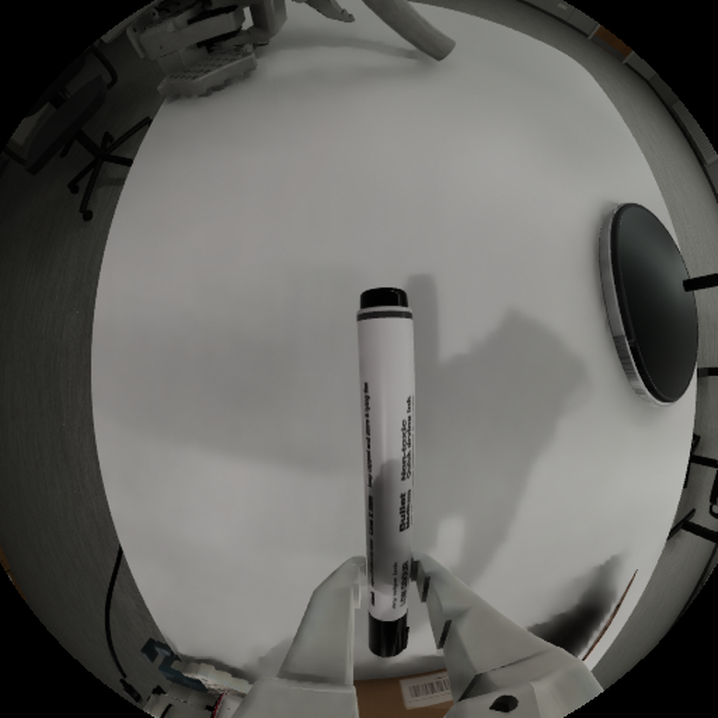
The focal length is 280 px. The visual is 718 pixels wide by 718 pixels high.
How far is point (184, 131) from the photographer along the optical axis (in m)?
0.135

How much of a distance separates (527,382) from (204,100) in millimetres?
313

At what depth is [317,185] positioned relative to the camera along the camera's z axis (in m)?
0.138

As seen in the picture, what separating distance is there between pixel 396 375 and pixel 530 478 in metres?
0.132

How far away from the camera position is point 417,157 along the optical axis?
0.466 ft

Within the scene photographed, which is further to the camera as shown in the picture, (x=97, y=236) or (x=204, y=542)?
(x=97, y=236)

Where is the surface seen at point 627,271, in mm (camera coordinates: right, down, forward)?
(187, -61, 128)

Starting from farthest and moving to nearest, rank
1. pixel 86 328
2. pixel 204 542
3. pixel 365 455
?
pixel 86 328, pixel 204 542, pixel 365 455

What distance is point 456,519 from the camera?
0.135 metres

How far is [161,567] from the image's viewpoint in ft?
0.404

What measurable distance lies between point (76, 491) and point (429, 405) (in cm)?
167.4

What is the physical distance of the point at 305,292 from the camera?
0.444 feet

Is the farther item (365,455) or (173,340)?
(173,340)

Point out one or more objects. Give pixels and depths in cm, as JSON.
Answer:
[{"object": "white pen", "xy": [375, 338], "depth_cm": 7.2}]

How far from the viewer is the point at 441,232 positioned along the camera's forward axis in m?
0.140

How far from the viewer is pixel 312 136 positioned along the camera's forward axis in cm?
13.9

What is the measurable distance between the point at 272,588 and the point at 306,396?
0.407 ft

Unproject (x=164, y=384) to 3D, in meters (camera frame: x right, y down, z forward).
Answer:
(-0.106, 0.014, 0.129)
